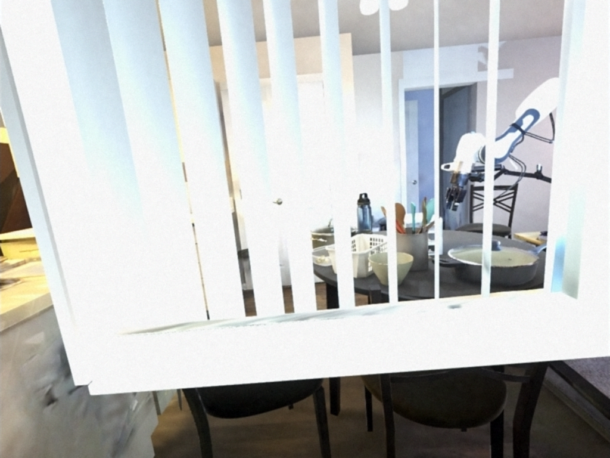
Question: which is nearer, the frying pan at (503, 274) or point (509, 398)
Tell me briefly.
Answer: The frying pan at (503, 274).

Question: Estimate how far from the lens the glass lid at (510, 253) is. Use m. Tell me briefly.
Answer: 0.98 m, roughly.

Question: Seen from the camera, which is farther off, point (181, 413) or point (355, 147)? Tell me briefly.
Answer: Point (355, 147) is farther.

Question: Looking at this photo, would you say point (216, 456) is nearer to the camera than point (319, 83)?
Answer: yes

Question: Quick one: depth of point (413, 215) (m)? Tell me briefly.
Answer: 1.06 m from the camera.

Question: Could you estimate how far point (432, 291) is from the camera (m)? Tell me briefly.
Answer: I'd estimate 0.95 m.

